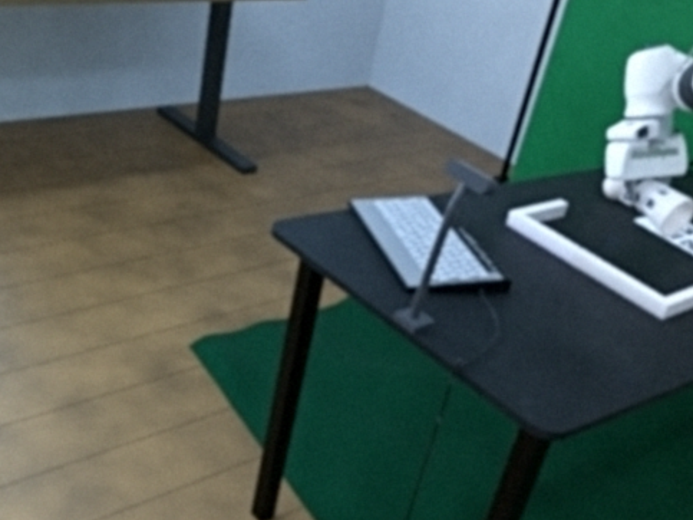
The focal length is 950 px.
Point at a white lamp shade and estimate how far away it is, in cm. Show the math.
Location: (652, 204)
Endpoints: (639, 198), (686, 222)
Size in the image = sqrt((686 - 639)**2 + (222 - 198)**2) = 53 px
Physical size ~ 10.6 cm
Depth = focal length * physical size / size in the image = 950 * 10.6 / 53 = 190.0 cm
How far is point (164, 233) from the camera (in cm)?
322.8
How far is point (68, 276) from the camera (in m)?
2.889
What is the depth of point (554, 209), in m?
2.038
